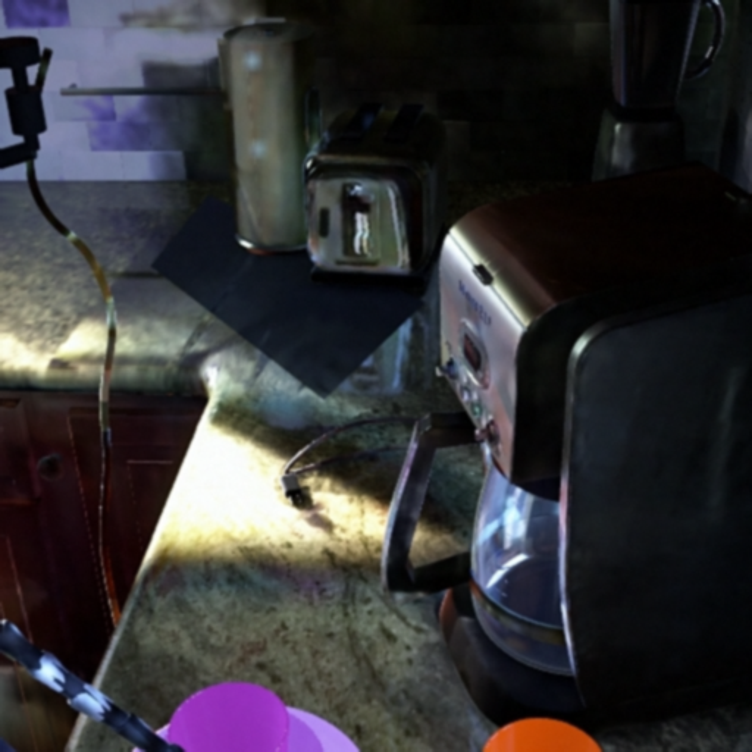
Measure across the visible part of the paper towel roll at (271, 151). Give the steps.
Physical span ≈ 29.3 cm
Endpoints: (265, 22), (277, 244)
Span in the image = √((277 − 265)² + (244 − 22)²) = 222 px
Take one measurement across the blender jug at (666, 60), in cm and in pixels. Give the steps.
Physical span ≈ 13.9 cm
Endpoints: (612, 60), (713, 60)
Span in the image = 713 − 612 = 101 px
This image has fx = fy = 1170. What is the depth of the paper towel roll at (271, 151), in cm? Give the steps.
Depth = focal length × physical span / span in the image = 1170 × 29.3 / 222 = 154.4 cm
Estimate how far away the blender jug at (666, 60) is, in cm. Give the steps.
Depth = focal length × physical span / span in the image = 1170 × 13.9 / 101 = 161.0 cm
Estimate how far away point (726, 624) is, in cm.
82.2
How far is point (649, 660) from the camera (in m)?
0.820
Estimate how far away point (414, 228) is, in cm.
144.7
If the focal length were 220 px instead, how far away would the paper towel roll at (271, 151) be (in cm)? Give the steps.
Depth = focal length × physical span / span in the image = 220 × 29.3 / 222 = 29.0 cm
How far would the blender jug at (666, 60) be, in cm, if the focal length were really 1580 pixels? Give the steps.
Depth = focal length × physical span / span in the image = 1580 × 13.9 / 101 = 217.4 cm
